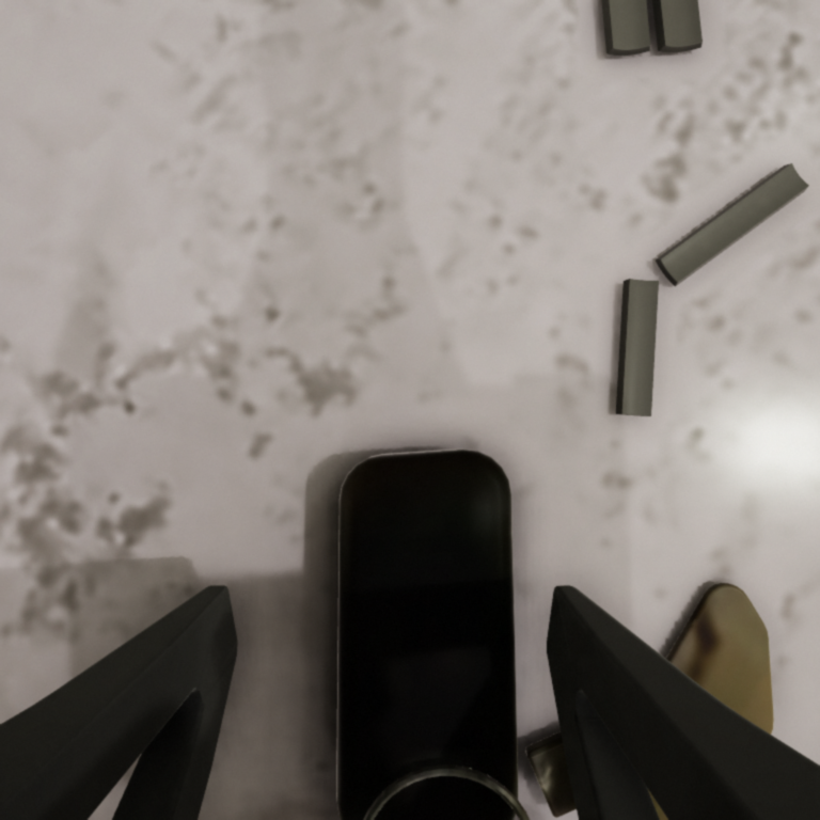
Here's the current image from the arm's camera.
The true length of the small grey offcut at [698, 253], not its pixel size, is 32 mm.
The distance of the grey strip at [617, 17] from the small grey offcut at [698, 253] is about 48 mm.
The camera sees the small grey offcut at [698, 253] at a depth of 101 mm.
